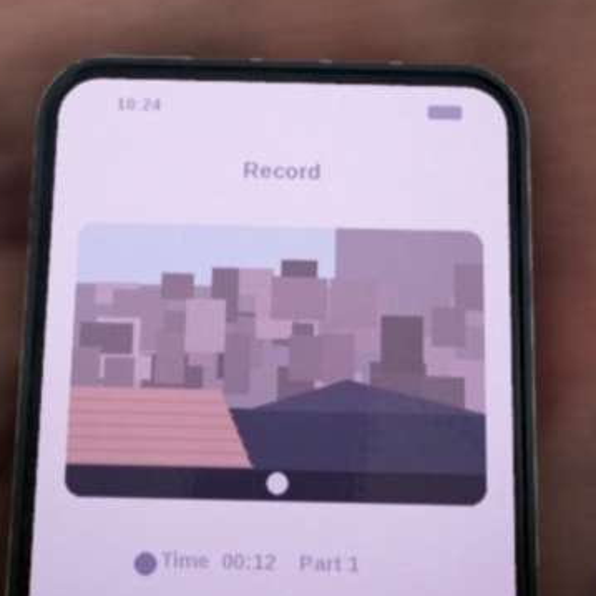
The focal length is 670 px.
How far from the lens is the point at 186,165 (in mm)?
100

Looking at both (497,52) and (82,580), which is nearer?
(82,580)

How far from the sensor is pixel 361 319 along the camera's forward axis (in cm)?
9.8

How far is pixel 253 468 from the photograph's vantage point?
94 millimetres

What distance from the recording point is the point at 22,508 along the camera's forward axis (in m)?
0.091

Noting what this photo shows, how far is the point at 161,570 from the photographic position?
91 mm

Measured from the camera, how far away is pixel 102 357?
0.313 feet

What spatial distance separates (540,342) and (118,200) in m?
0.070

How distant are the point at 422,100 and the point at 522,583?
72 millimetres

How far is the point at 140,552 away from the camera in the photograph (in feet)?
0.300

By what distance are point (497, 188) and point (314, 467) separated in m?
0.050

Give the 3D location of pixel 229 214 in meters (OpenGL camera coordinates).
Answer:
(-0.010, 0.012, -0.100)

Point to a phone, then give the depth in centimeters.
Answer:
[223,268], 9.8 centimeters

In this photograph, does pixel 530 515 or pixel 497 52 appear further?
pixel 497 52

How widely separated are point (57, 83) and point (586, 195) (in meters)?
0.086

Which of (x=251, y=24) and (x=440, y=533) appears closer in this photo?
(x=440, y=533)

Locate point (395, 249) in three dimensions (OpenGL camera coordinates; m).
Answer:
(0.014, 0.007, -0.100)

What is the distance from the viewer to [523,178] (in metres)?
0.102
